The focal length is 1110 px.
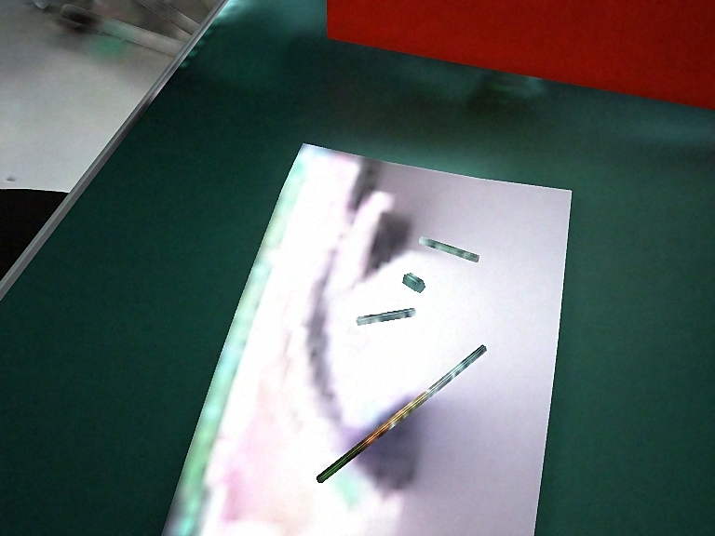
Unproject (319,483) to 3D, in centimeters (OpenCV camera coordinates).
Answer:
(-0.6, 3.7, 18.9)

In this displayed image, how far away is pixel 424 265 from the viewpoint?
0.236m

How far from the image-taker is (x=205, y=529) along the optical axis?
18.0 cm

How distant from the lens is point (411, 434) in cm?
19.8

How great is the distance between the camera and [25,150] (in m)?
1.604

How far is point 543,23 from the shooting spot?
0.296 m

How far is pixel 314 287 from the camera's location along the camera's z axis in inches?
9.02

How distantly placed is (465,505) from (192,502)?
0.046 meters

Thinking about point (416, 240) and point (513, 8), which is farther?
point (513, 8)

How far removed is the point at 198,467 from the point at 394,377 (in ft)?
0.136

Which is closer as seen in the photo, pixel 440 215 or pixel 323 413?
pixel 323 413

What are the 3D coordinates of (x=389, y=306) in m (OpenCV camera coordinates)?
(0.007, 0.008, 0.225)

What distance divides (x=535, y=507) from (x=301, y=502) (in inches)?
1.55

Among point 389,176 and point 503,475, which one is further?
point 389,176

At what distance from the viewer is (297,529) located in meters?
0.181

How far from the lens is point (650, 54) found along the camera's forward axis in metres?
0.292

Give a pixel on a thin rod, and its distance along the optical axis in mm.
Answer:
(401, 416), 199 mm

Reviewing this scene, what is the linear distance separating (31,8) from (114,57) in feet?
0.780
